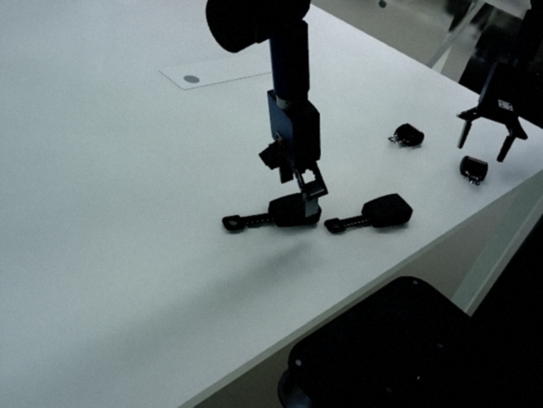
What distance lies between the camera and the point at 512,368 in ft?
2.89

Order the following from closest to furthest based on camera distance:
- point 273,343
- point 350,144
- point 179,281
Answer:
point 273,343, point 179,281, point 350,144

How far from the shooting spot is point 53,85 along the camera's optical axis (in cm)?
102.5

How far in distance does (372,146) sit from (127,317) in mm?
653

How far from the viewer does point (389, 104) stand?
4.223 ft

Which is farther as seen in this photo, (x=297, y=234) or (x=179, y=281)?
(x=297, y=234)

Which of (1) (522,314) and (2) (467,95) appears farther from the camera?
(2) (467,95)

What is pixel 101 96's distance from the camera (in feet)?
3.39

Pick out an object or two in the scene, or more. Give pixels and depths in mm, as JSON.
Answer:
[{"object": "black seat belt buckle", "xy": [283, 217], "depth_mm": 829}]

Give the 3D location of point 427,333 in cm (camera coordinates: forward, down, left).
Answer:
(121.8, 29.5, -35.5)

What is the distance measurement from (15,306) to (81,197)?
21.4 centimetres

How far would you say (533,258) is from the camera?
0.81 metres

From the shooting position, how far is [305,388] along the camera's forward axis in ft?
3.40

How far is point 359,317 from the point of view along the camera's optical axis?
3.975ft

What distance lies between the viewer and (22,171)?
81.6 centimetres

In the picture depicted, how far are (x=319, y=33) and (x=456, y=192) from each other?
740 mm

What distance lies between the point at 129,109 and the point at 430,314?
2.699 ft

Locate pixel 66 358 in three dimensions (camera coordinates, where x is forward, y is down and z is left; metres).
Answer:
(0.592, 0.170, 0.227)
